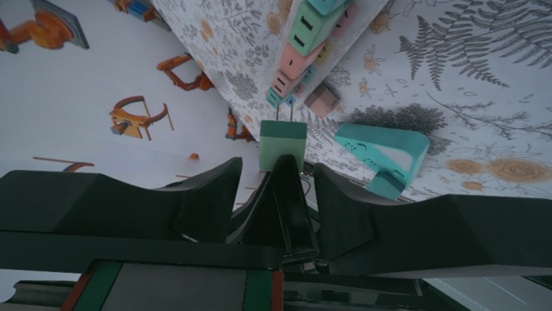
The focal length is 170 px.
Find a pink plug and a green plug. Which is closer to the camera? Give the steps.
Pink plug: at (322, 97), depth: about 27.1 cm
Green plug: at (272, 137), depth: about 14.6 cm
Compare the depths: 14.6 < 27.1
Closer: green plug
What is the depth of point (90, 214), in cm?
3.5
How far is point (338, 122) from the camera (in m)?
0.324
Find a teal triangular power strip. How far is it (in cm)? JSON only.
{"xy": [389, 147], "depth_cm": 22.1}
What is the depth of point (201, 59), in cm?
54.2
